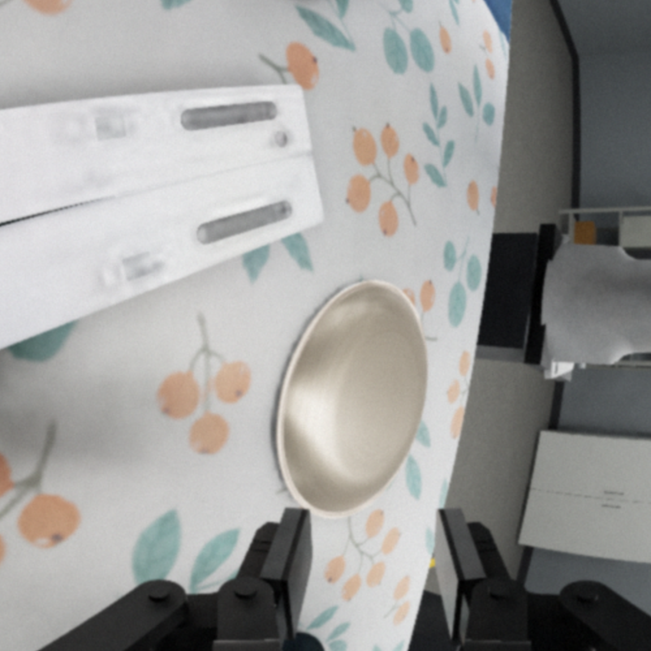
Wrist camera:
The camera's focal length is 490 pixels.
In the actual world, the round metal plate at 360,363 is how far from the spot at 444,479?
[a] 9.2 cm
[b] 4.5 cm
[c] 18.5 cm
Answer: [c] 18.5 cm
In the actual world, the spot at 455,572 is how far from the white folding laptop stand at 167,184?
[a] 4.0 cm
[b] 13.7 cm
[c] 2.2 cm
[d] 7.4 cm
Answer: [b] 13.7 cm
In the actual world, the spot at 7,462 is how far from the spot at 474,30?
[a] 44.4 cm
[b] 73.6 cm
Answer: [a] 44.4 cm
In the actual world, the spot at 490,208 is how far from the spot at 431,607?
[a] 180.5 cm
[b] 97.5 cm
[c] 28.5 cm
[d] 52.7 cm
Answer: [d] 52.7 cm
